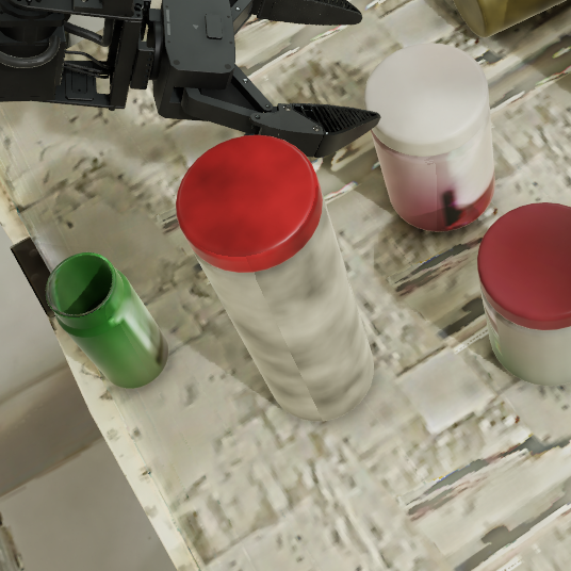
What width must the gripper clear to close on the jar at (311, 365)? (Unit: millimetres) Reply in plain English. Probably around 85mm.
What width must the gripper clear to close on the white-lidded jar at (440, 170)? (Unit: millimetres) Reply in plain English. Probably around 90mm.
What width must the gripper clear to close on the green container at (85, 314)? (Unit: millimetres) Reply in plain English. Probably around 58mm.
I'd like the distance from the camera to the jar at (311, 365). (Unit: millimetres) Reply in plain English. Around 810mm.
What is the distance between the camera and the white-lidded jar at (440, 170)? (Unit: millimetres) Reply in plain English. It's 885mm away.
